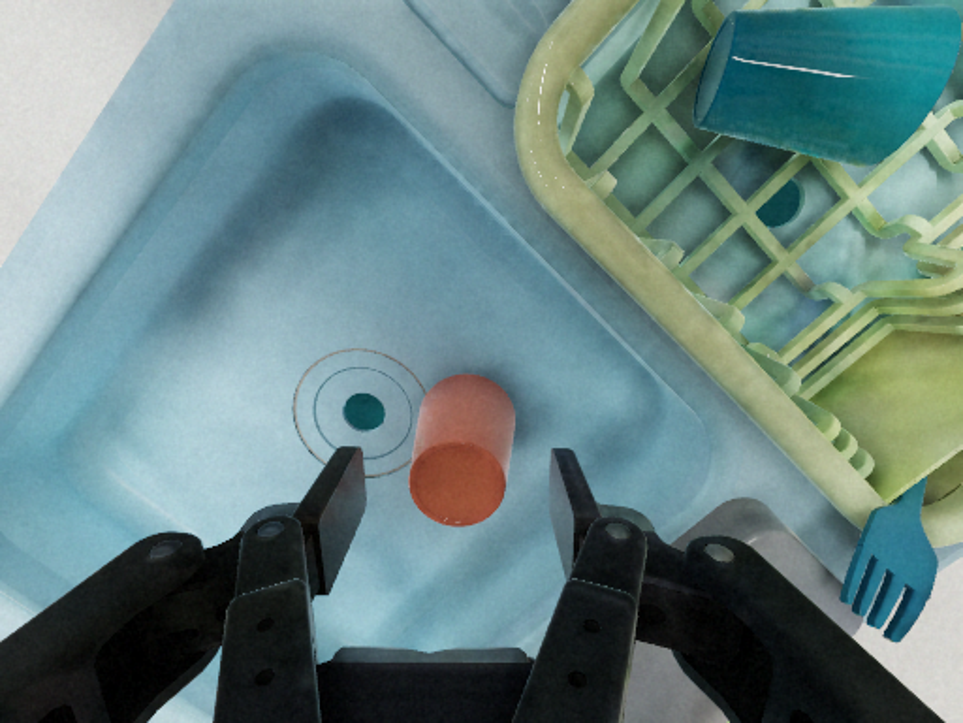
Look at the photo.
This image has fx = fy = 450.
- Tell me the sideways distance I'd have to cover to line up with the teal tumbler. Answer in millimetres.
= 100 to the right
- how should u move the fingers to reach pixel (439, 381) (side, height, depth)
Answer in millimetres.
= 10 to the left; 11 up; 51 forward
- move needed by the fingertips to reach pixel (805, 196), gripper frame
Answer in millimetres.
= 129 to the right; 84 up; 52 forward
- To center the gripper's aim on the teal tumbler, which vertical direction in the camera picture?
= up
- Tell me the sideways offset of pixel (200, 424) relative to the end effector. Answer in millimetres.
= 113 to the left
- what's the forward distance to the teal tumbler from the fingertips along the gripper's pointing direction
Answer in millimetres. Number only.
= 10
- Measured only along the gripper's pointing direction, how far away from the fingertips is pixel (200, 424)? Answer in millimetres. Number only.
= 50
